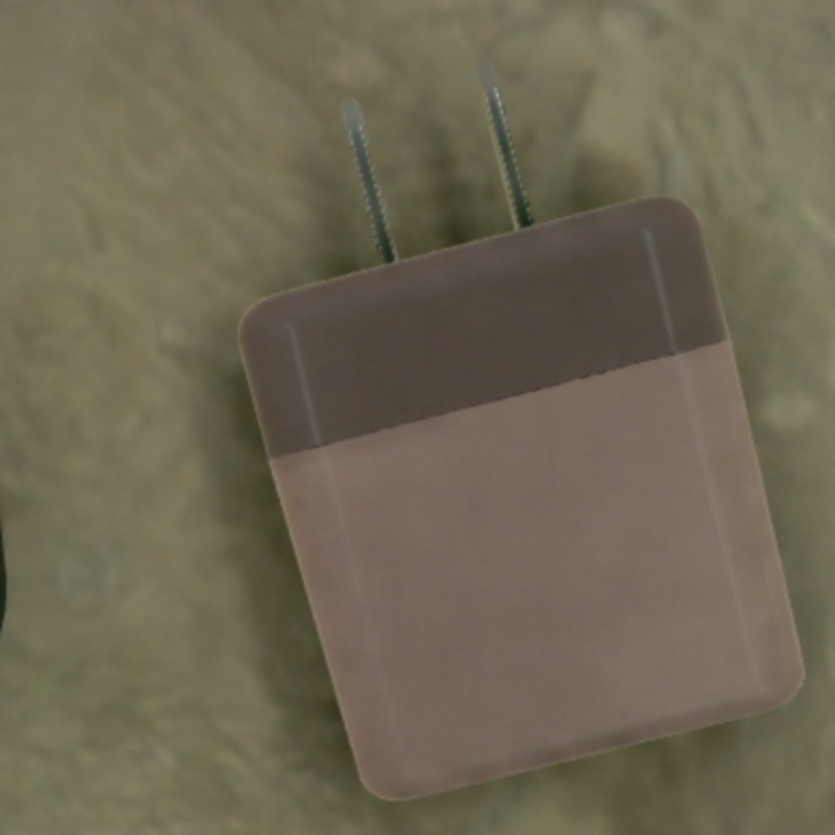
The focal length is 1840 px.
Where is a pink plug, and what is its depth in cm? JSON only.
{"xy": [502, 450], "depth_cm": 15.6}
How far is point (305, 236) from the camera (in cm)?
18.4
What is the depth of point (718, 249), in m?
0.182
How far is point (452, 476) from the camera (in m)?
0.156
